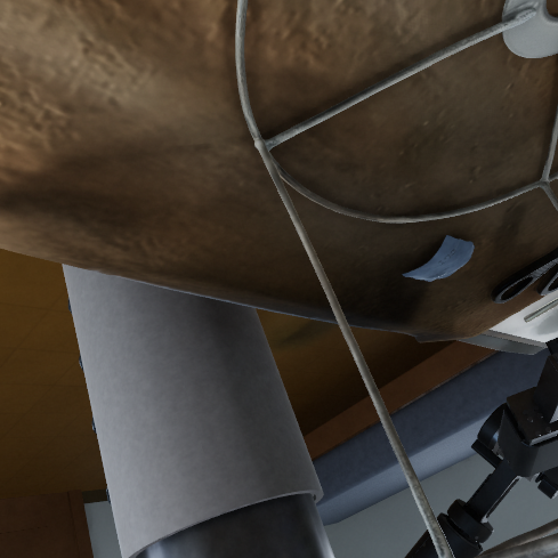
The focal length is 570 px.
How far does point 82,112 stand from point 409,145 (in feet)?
0.567

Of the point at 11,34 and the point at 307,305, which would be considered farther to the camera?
the point at 307,305

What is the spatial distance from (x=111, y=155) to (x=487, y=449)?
0.553 meters

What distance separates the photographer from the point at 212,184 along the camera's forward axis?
0.973ft

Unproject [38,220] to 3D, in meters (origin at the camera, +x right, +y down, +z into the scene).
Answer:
(-0.113, -0.027, 0.279)

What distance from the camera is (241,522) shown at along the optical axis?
1.376ft

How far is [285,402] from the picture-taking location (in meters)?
0.513

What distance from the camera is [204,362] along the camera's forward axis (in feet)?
1.573

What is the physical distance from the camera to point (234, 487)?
0.423 metres

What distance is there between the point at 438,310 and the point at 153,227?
324 mm

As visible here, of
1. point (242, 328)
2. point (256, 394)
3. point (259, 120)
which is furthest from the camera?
point (242, 328)

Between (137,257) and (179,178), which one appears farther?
(137,257)

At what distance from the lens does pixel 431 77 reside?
0.934 ft

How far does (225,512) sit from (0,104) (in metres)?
0.315

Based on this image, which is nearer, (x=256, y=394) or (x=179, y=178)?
(x=179, y=178)

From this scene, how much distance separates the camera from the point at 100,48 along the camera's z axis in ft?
0.718

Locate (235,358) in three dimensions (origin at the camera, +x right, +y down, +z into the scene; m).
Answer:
(-0.037, 0.070, 0.494)

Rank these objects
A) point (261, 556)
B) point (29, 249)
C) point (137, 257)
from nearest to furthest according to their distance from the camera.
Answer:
point (29, 249), point (137, 257), point (261, 556)

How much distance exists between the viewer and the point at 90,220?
29.0cm

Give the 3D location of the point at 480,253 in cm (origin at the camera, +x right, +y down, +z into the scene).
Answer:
(16.6, -2.0, 46.7)

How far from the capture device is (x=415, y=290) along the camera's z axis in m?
0.485

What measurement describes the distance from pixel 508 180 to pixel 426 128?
10.6 cm

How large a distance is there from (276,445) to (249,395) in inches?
1.88
